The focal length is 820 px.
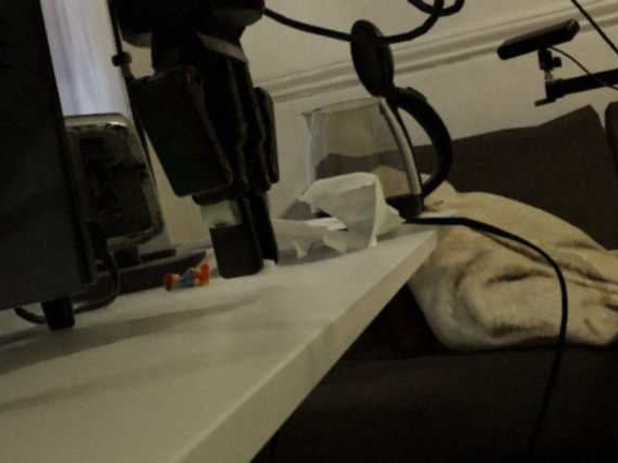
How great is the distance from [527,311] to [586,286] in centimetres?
15.1

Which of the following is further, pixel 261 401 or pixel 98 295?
pixel 98 295

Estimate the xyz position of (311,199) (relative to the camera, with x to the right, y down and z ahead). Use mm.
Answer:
(2, -25, 658)

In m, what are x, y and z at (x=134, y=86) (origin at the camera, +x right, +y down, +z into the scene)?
(-0.076, -0.063, 0.354)

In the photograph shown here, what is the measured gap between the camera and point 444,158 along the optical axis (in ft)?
3.882

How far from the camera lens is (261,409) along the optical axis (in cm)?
20.2

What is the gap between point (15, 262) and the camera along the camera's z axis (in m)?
0.433

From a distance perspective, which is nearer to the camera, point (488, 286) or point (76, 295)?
point (76, 295)

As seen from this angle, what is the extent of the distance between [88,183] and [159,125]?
20.42 inches

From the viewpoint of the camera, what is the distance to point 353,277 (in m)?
0.440

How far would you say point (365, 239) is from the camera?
0.708 metres

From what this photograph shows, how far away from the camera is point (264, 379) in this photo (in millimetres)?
208

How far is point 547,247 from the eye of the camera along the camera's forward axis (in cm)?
177.8

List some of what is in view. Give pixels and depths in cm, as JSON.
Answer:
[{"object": "kettle power cord", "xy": [494, 230], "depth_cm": 79.9}, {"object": "crumpled white paper", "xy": [364, 190], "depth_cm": 68.3}, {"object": "small toy figurine", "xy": [186, 279], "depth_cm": 59.8}, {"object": "black power cord", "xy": [105, 300], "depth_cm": 55.9}, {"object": "glass kettle", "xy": [330, 147], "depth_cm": 110.5}]

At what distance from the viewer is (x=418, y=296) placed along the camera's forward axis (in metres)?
1.771

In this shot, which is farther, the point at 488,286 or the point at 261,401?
the point at 488,286

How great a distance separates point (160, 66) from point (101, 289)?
333 millimetres

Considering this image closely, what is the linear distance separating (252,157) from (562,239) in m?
1.508
